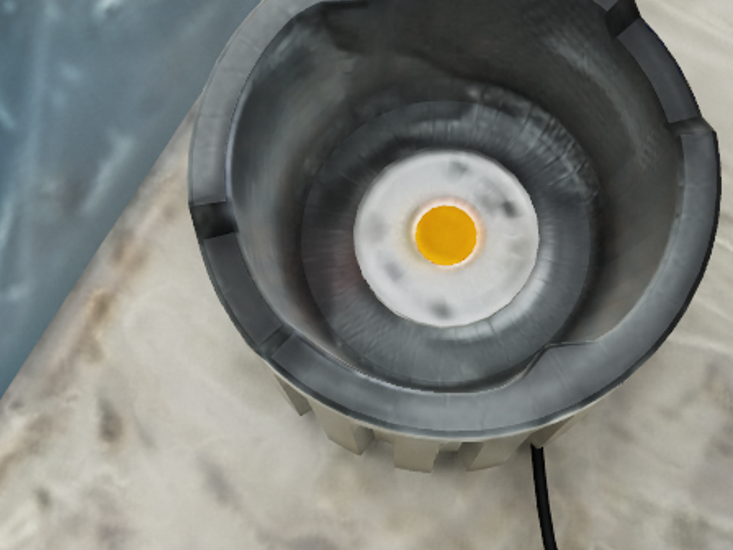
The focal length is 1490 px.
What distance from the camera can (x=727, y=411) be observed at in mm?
218

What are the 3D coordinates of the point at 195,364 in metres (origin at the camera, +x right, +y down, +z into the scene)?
(-0.025, 0.013, 0.221)

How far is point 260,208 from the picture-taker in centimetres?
18.6

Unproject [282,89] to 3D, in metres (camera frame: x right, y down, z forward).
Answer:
(-0.010, -0.023, 0.183)

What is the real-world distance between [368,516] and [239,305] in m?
0.057

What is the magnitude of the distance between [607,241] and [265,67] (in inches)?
2.13

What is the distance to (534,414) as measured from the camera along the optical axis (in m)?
0.164

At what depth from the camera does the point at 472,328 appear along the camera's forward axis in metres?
0.200

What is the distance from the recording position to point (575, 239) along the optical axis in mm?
202

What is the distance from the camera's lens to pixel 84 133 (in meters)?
0.233

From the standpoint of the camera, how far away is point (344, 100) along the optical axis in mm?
200

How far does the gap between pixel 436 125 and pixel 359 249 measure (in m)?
0.021

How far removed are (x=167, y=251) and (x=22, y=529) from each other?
0.148 feet

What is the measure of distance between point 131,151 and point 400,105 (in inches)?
1.91

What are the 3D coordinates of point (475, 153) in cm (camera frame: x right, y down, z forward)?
(1.5, -1.7, 20.3)

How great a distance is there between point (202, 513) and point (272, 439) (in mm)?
14

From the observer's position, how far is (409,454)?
189 mm

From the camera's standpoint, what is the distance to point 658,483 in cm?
21.6
